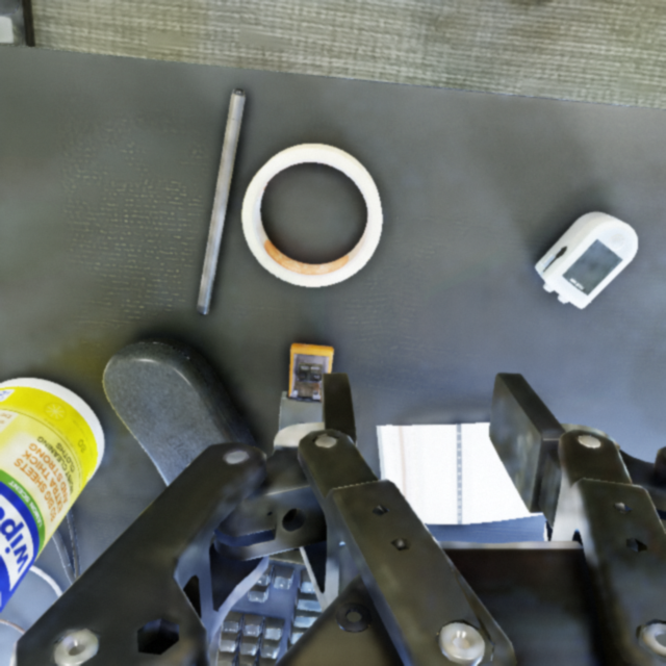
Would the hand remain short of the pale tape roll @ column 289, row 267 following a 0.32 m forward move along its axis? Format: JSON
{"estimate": false}

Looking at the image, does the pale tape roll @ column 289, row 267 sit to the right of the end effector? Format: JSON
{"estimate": false}

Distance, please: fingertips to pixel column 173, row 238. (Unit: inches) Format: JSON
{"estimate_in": 12.0}

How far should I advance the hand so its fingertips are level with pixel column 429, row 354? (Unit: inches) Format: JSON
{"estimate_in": 10.5}

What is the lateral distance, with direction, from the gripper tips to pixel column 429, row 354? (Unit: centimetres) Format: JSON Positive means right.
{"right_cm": 5.7}

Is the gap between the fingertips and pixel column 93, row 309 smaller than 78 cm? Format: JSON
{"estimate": true}

